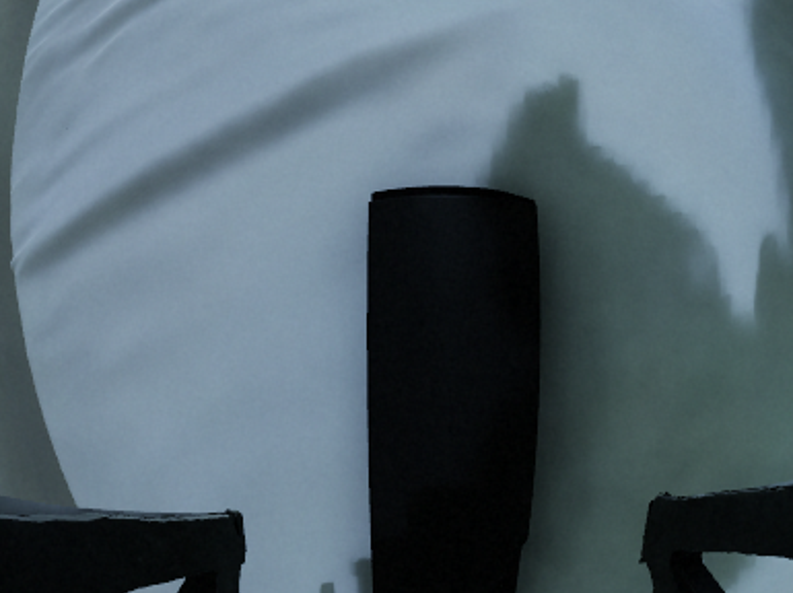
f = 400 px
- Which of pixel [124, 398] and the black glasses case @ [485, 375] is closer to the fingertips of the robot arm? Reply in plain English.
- The nearer one: the black glasses case @ [485, 375].
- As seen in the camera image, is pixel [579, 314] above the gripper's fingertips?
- Yes.
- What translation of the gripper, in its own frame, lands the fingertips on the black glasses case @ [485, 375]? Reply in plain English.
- It's 1.3 cm right, 2.8 cm up and 4.2 cm forward in the gripper's frame.
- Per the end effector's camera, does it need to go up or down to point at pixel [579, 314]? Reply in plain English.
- Head up to aim at pixel [579, 314].
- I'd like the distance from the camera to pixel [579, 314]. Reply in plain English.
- I'd say 13.1 cm.
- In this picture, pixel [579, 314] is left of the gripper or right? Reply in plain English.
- Hmm, right.
